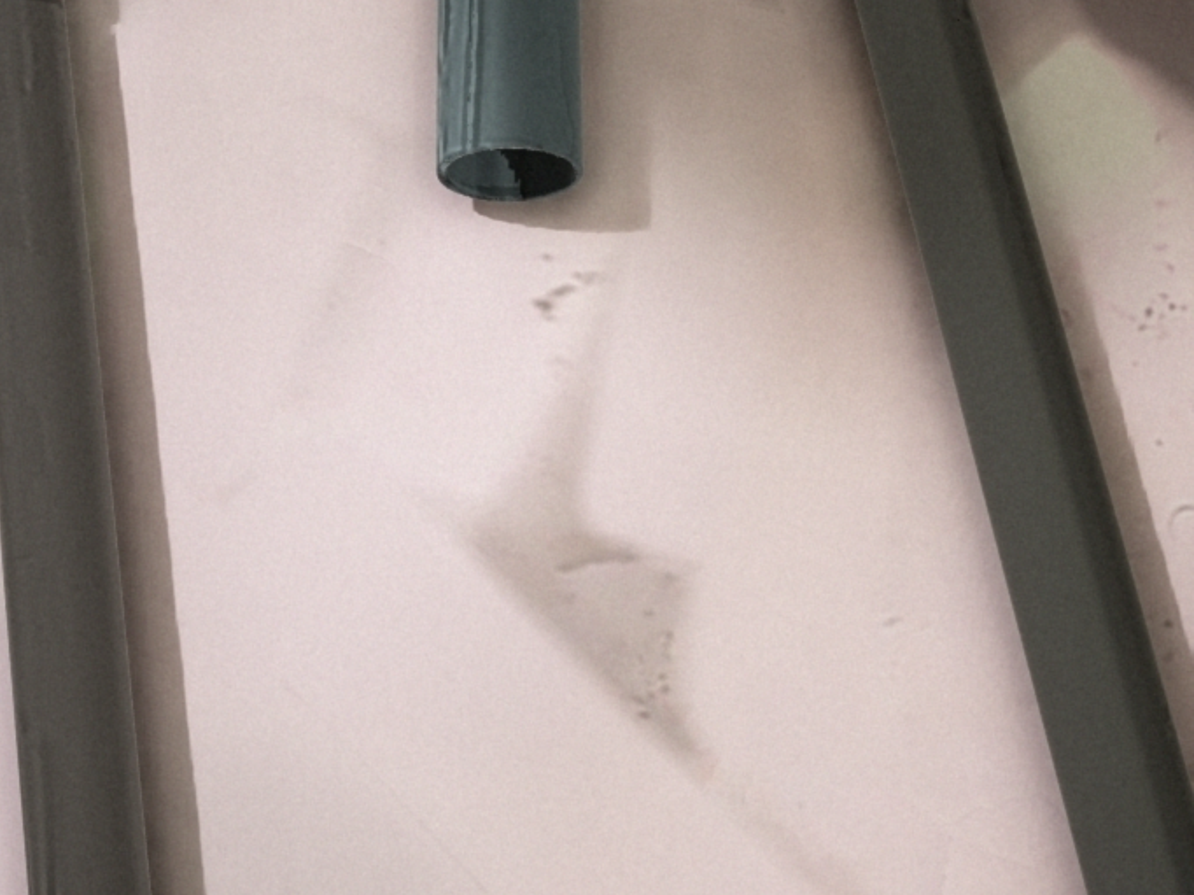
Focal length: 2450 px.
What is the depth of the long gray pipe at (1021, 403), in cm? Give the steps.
Real size ≈ 2.9 cm
Endpoints: (963, 418), (1080, 388)
Size in pixels = √((1080 - 963)² + (418 - 388)²) = 121 px
Depth = focal length × real size / size in pixels = 2450 × 2.9 / 121 = 58.7 cm
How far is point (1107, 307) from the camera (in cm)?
62.2
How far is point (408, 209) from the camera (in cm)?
63.0
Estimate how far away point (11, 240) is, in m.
0.597
